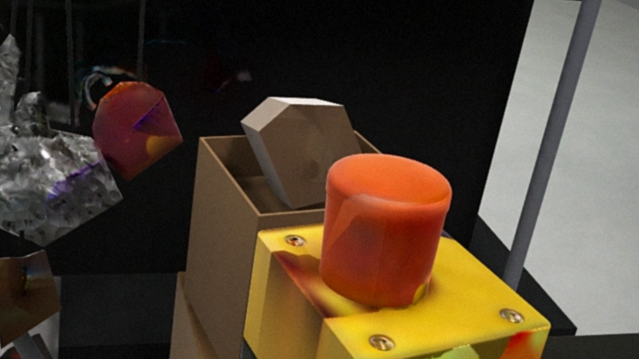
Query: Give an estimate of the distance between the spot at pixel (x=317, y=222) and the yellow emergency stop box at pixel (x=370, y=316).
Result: 63.9 centimetres
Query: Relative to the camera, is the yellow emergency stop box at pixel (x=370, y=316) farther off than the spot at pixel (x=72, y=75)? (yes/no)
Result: No
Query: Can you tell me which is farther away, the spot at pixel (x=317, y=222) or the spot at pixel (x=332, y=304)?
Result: The spot at pixel (x=317, y=222)
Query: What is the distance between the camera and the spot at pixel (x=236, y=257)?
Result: 90.8 centimetres
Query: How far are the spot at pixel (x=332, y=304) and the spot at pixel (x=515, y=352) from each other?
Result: 5.6 centimetres
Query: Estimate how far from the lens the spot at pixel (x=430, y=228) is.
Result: 23.7 centimetres
